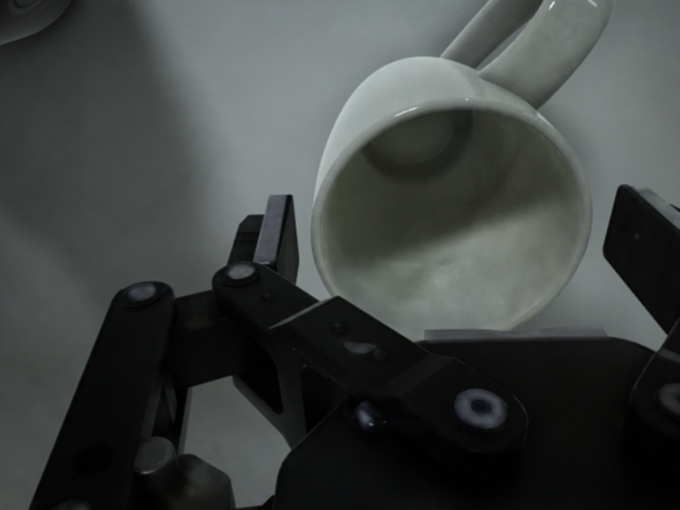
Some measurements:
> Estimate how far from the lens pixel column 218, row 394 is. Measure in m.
0.311
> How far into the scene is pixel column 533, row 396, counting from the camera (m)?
0.081
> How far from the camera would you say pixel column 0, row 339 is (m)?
0.293
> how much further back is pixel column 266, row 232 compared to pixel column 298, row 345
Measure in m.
0.042
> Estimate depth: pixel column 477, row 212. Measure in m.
0.202
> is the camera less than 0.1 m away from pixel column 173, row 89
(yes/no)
No
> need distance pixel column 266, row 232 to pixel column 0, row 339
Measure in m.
0.232
